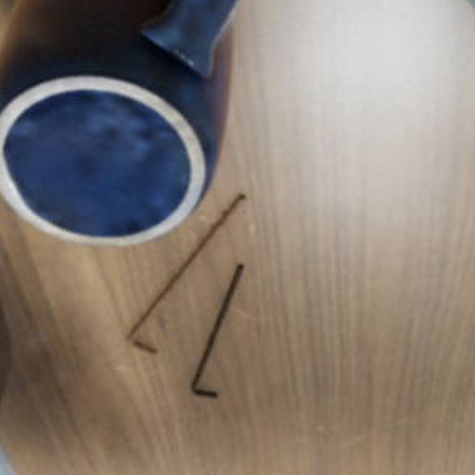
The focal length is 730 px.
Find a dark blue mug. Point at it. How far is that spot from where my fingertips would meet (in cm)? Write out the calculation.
Where the fingertips would meet: pixel (247, 288), depth ≈ 13.0 cm
Dark blue mug: pixel (133, 16), depth ≈ 21.3 cm
Ahead = object depth - fingertip depth = 21.3 - 13.0 = 8.3 cm
Right of the fingertips ≈ -3.2 cm
Down from the fingertips ≈ -7.1 cm
Distance = √(ahead² + right² + down²) = √(8.3² + (-3.2)² + (-7.1)²) = 11.4 cm
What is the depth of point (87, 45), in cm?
20.0
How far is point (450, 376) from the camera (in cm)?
45.4
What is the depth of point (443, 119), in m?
0.331
